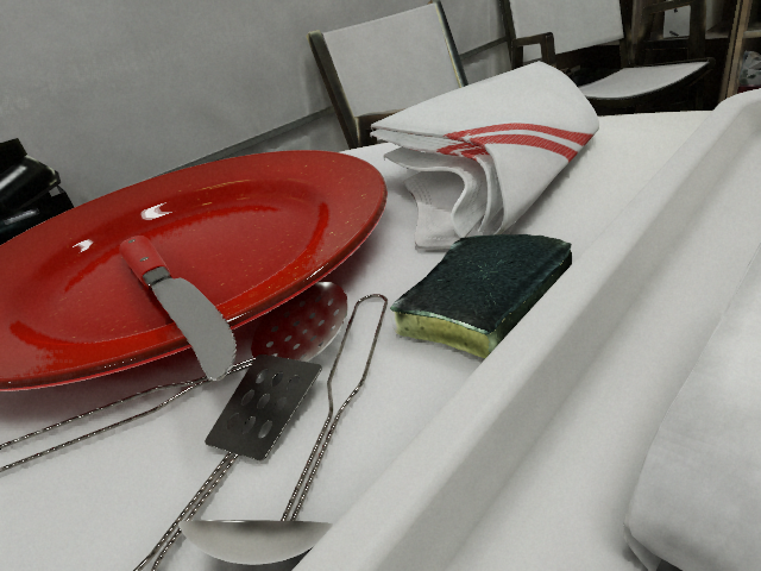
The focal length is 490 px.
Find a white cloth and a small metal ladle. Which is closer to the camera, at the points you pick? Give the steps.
White cloth: at (457, 186), depth ≈ 30.9 cm
Small metal ladle: at (300, 539), depth ≈ 10.7 cm
Compare the depths: 10.7 < 30.9
Closer: small metal ladle
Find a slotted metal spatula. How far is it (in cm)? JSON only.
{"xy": [225, 435], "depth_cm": 16.2}
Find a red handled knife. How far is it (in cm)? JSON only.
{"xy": [206, 346], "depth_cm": 16.8}
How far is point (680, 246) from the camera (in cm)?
19.6
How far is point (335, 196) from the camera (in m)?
0.298
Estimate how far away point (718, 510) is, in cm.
8.6
